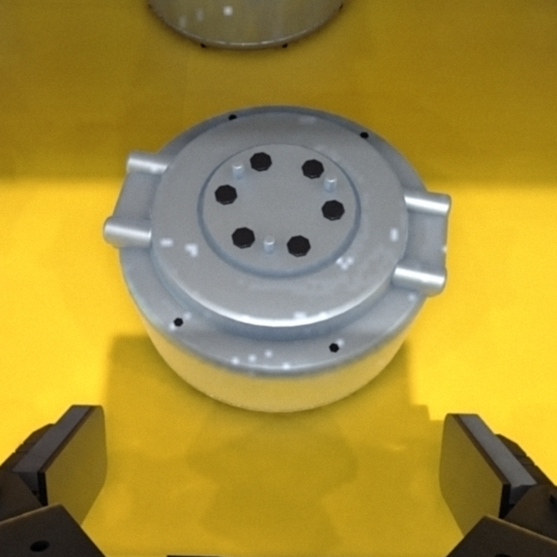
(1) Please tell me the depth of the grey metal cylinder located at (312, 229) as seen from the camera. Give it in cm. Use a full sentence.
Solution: The grey metal cylinder located at (312, 229) appears at a camera distance of 16 centimetres.
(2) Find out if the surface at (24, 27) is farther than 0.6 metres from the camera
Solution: no
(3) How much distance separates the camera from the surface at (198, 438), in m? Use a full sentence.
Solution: The surface at (198, 438) has a depth from the camera of 0.17 metres.
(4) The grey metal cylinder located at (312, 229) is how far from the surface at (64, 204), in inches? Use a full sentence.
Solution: The direct distance between the surface at (64, 204) and the grey metal cylinder located at (312, 229) works out to 4 inches.
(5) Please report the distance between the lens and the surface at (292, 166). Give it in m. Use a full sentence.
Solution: Along the camera's viewing axis, the surface at (292, 166) is 0.17 metres out.
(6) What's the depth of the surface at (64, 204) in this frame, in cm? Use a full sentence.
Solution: From the lens, the surface at (64, 204) is about 22 centimetres away.
